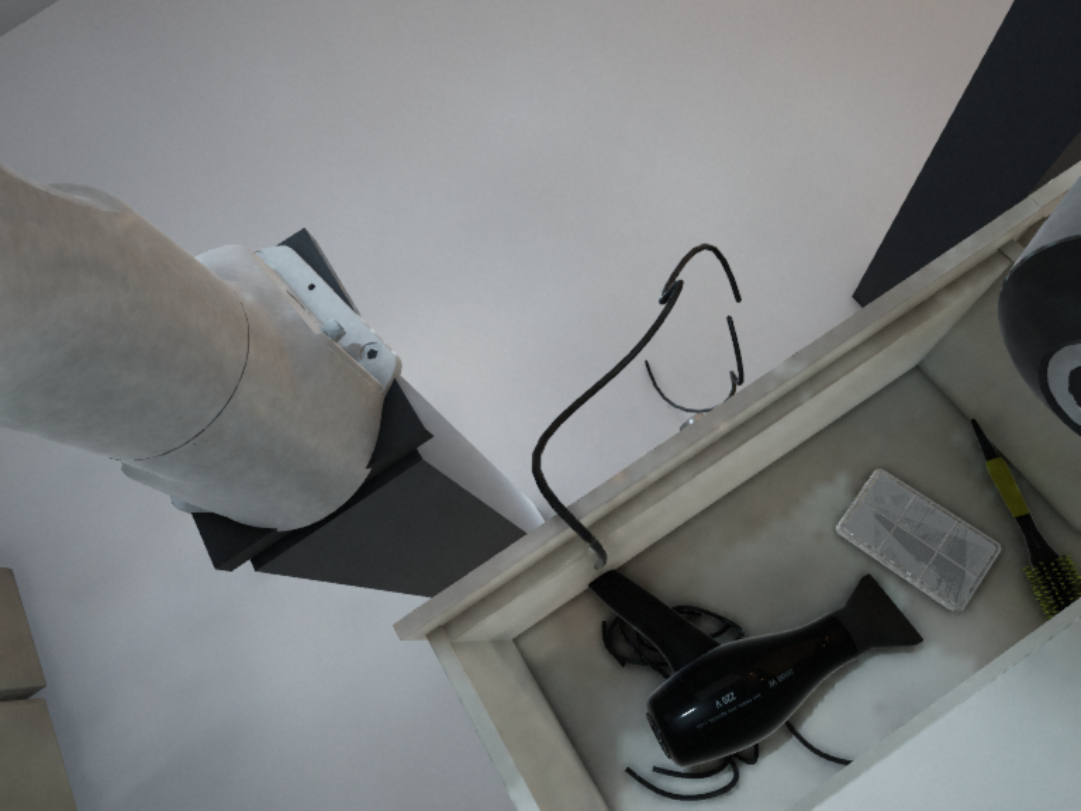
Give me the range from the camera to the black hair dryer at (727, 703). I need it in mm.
578

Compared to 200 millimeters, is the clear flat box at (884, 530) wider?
no

